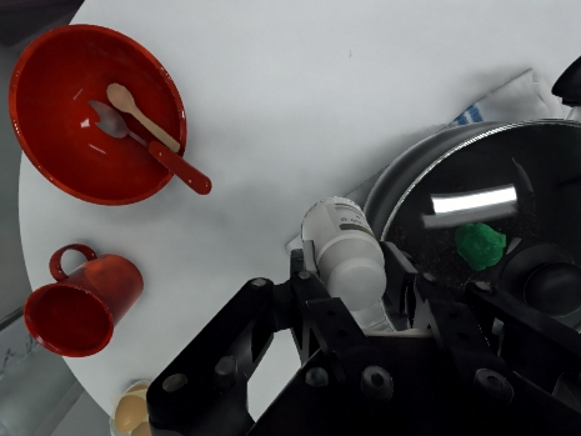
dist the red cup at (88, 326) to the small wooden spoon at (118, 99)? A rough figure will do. 11 inches
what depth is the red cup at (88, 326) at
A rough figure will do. 14 inches
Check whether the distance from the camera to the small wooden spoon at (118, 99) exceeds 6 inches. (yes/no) yes
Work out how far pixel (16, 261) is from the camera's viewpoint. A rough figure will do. 30 inches
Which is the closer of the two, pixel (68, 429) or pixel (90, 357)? pixel (90, 357)
